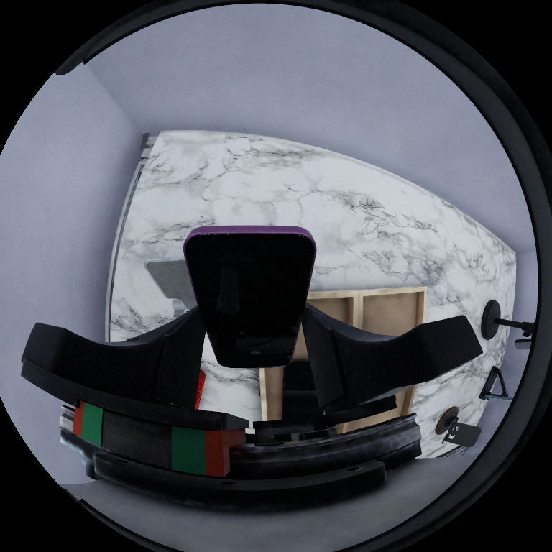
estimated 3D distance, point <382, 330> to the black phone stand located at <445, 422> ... 412 millimeters.
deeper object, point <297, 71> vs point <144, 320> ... Point <144, 320>.
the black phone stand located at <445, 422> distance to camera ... 323 millimeters.
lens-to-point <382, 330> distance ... 308 millimeters.
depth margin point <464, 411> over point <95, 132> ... 165 millimeters.
